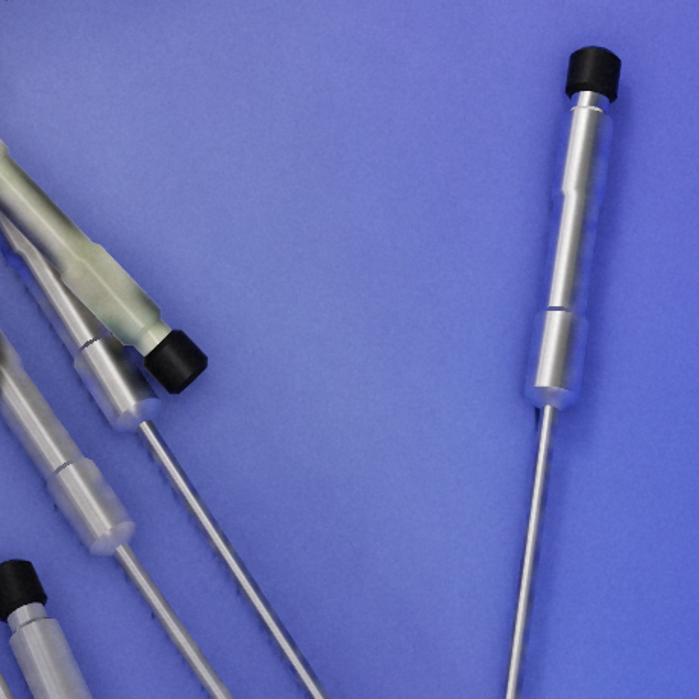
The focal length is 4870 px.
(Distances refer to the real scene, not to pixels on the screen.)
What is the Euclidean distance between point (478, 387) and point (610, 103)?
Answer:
0.036 m
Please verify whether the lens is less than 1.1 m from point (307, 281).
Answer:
yes
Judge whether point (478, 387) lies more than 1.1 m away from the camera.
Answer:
no
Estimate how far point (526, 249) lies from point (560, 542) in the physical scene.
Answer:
0.035 m
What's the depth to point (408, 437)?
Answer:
0.533 m
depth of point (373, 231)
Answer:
0.544 m
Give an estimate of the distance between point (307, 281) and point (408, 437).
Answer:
0.022 m
